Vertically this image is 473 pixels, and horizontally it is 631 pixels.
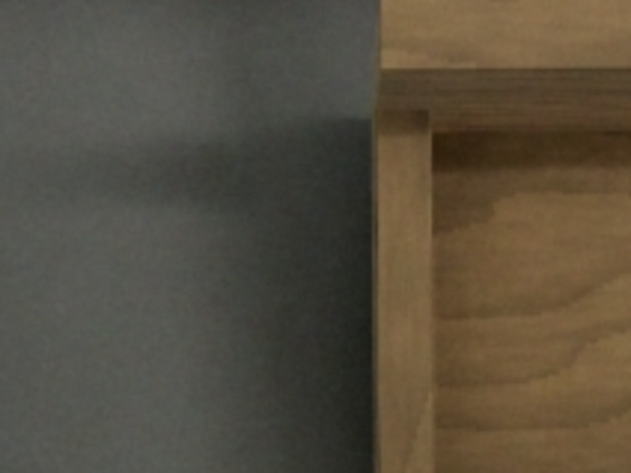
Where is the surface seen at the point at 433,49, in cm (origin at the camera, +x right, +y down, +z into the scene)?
(0.9, -1.4, 11.4)

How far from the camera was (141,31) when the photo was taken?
0.179 metres

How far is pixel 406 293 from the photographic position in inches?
5.34

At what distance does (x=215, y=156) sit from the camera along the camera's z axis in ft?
0.570

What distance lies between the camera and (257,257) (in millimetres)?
169

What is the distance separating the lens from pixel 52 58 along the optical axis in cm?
17.8

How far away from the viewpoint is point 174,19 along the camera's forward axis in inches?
7.08

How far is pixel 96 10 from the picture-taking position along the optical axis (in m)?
0.180

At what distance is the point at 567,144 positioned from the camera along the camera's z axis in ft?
0.502

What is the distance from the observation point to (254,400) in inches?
6.45

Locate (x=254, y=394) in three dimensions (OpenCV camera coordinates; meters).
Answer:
(-0.007, 0.017, 0.164)

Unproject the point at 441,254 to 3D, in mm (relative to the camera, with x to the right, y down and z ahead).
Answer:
(13, 2, 153)

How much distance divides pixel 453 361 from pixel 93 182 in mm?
48
